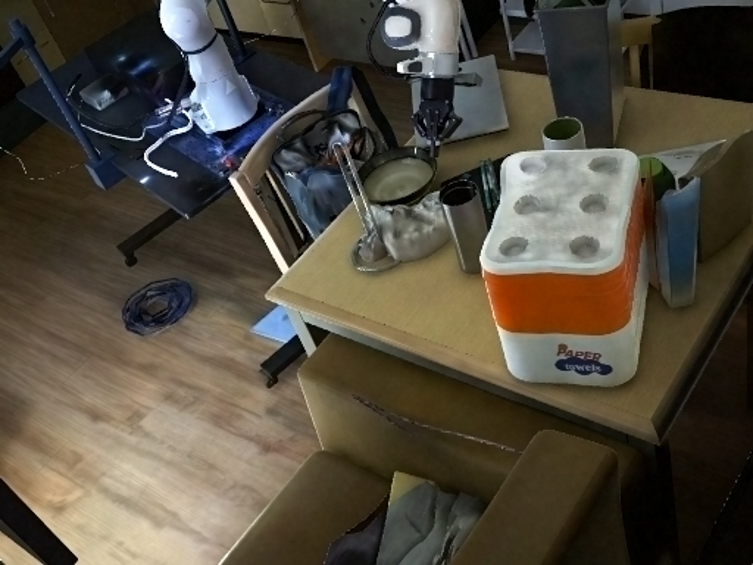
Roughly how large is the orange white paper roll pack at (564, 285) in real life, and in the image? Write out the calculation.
Physical size: about 40.3 cm
Endpoints: (564, 150), (564, 382)
Size in the image = 382 - 150 = 232 px
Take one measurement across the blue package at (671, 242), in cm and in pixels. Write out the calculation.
Physical size: about 6.3 cm
Endpoints: (658, 242), (696, 242)
Size in the image = 696 - 658 = 38 px
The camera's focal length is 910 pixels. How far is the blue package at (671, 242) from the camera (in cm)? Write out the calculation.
Depth = focal length * physical size / size in the image = 910 * 6.3 / 38 = 150.9 cm
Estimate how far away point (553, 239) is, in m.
1.434
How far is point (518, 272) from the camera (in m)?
1.422
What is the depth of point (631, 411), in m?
1.522
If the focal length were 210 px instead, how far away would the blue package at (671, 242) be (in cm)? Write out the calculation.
Depth = focal length * physical size / size in the image = 210 * 6.3 / 38 = 34.8 cm
